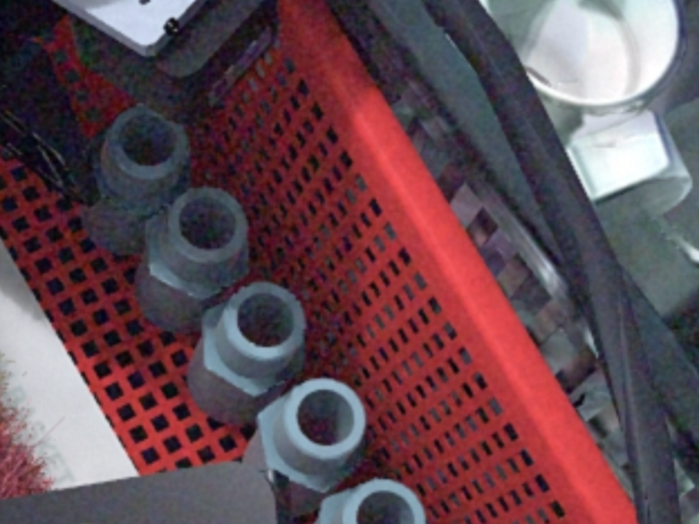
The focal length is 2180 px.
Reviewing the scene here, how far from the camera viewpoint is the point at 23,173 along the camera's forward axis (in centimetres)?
72.8

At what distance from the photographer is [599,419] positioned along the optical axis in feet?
2.125

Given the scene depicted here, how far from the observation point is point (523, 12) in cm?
71.4

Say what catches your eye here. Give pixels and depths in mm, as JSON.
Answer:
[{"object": "red mesh basket", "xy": [523, 372], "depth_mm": 598}]

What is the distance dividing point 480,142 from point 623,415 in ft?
1.163

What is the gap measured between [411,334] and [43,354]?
0.132 m

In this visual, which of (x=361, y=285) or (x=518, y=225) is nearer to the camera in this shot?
(x=518, y=225)

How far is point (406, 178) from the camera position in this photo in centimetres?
61.1

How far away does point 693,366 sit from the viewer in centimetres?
58.7

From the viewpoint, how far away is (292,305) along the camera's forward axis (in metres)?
0.656

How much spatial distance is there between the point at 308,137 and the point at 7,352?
0.129 meters

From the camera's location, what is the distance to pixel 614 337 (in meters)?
0.246

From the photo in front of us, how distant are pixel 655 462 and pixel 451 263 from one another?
1.193ft

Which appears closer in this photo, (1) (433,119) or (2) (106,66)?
(2) (106,66)

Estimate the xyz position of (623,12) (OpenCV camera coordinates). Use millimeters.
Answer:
(88, -80, 695)

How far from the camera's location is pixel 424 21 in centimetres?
60.5

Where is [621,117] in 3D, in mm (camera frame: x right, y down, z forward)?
(82, -44, 656)
